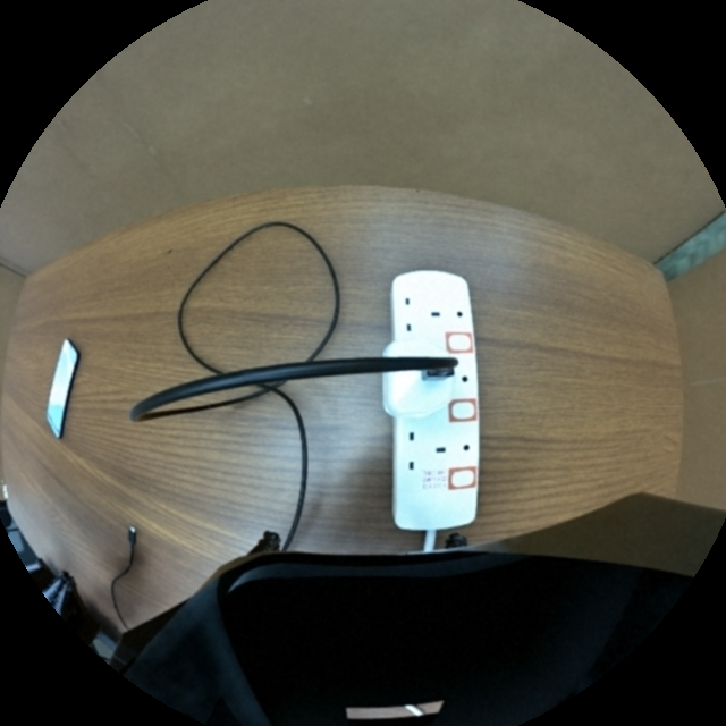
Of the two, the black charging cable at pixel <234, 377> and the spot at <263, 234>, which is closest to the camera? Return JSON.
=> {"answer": "black charging cable at pixel <234, 377>"}
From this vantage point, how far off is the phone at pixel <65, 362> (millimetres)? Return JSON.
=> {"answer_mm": 251}
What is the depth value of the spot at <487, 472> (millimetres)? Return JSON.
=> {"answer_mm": 208}
